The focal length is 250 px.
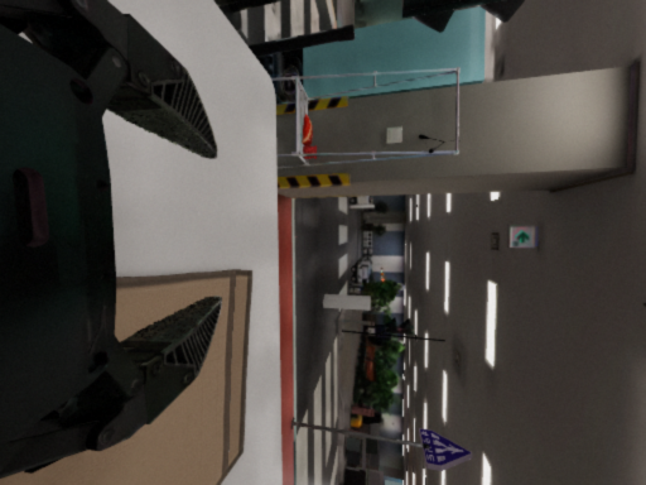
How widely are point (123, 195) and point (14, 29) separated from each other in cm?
20.1

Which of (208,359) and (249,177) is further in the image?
(249,177)

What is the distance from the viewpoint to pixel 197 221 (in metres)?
0.341

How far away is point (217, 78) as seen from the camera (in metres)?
0.380

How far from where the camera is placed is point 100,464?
22.1 cm

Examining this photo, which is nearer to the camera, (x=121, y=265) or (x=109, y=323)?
(x=109, y=323)

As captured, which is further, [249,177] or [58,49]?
[249,177]

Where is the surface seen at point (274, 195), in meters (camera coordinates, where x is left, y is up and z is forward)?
(0.113, 0.110, 0.584)

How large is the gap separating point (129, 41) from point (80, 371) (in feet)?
0.356

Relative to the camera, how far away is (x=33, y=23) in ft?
0.266

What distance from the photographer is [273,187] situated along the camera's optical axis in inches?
22.70

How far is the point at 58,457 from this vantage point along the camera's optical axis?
0.071 metres

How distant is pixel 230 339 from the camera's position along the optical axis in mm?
410

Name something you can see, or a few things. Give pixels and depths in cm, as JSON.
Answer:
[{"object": "rack", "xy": [299, 97], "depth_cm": 182.9}, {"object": "black bar", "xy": [333, 33], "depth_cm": 157.6}]

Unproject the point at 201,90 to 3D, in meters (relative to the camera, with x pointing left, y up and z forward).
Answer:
(0.168, 0.210, 0.346)

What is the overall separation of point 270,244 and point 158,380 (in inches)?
18.40

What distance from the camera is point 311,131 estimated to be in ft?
6.387

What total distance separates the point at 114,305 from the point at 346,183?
2.086 metres
